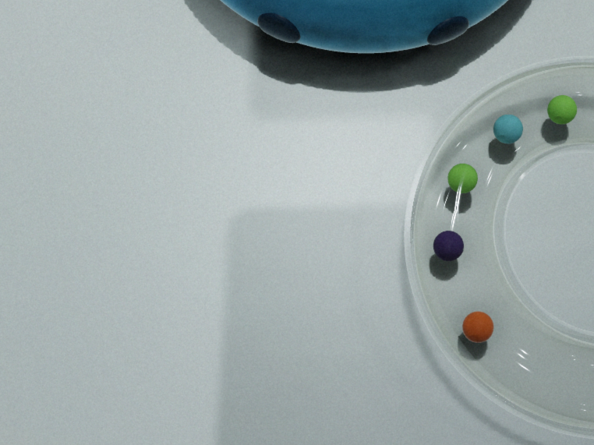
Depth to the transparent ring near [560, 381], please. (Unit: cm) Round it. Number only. 18
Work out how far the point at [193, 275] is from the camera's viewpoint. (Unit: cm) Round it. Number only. 21
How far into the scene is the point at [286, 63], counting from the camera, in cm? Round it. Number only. 23
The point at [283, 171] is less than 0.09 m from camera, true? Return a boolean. False
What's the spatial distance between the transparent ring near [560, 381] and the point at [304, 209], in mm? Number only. 69
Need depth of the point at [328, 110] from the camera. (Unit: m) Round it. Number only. 0.22
